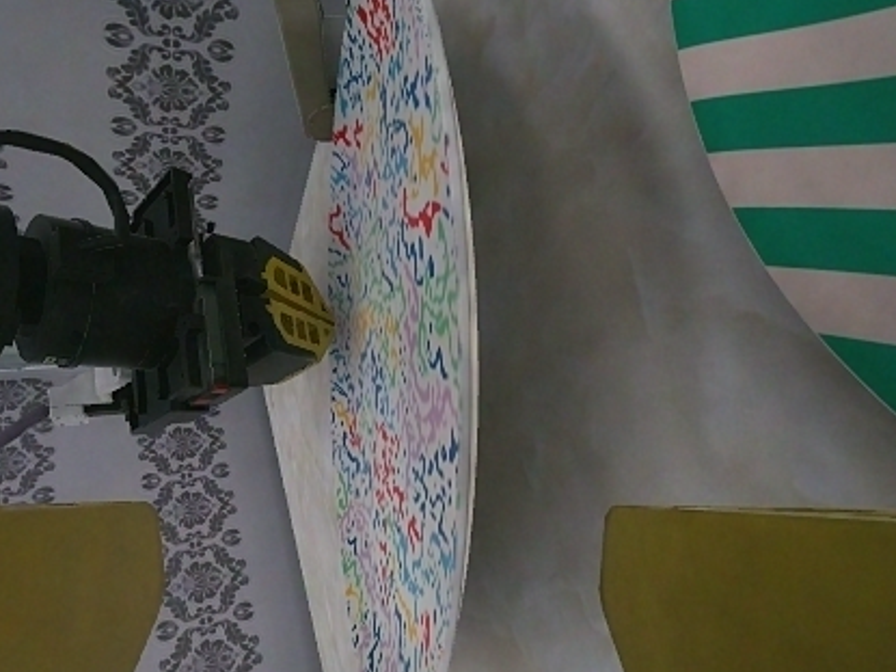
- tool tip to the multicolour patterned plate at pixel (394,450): 0.127 m
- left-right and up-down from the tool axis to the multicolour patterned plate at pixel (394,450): left by 0.001 m; down by 0.027 m
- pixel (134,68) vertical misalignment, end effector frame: up by 0.146 m
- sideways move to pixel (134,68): left by 0.157 m
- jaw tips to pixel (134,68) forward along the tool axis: 0.320 m
